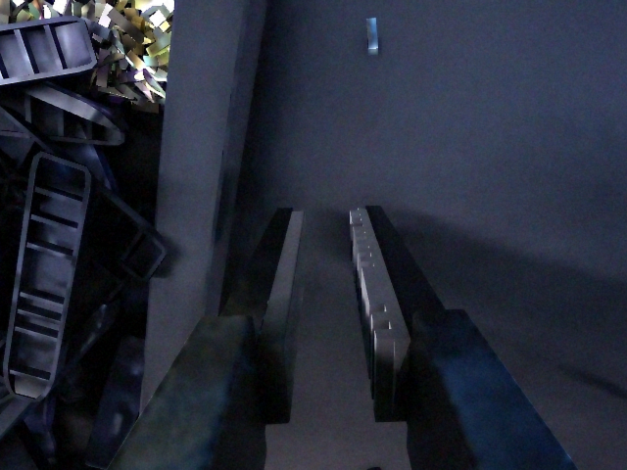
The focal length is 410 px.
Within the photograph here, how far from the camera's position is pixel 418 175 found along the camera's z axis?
113 mm

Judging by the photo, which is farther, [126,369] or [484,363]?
[126,369]

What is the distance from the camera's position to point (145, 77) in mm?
100

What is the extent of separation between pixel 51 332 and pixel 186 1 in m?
0.077

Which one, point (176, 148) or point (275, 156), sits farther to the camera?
point (275, 156)

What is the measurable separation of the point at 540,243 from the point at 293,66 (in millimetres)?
87

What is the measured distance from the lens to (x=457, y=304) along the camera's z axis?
12.6 cm

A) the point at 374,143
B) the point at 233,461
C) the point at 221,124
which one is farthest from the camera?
the point at 374,143

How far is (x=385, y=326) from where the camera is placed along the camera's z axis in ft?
0.165

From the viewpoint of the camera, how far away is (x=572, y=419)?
13.9 centimetres

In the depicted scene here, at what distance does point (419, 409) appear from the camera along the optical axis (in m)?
0.042

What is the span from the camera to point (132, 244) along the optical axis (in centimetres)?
9.8

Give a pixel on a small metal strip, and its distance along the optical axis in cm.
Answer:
[373,51], 10.2 cm

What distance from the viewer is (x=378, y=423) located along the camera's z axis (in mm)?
142

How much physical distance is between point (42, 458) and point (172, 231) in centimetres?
7.6

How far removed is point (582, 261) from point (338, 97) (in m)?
0.088

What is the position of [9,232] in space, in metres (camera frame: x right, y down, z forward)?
(-0.069, -0.001, 0.098)

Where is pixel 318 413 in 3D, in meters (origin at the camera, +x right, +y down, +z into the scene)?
(0.002, 0.061, 0.141)
